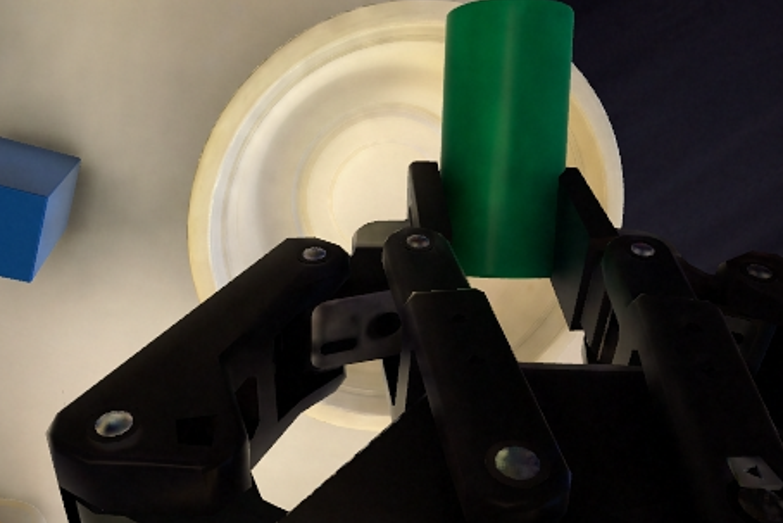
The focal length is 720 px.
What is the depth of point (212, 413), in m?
0.087
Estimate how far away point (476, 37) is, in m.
0.155
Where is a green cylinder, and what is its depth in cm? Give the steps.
Pixel: (497, 61)
Endpoints: (441, 134), (567, 139)
Size in the image = sqrt((567 - 441)^2 + (139 - 134)^2) = 126 px
Actual size ≈ 2.8 cm
Depth = focal length * actual size / size in the image = 720 * 2.8 / 126 = 16.0 cm
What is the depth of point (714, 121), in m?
1.157
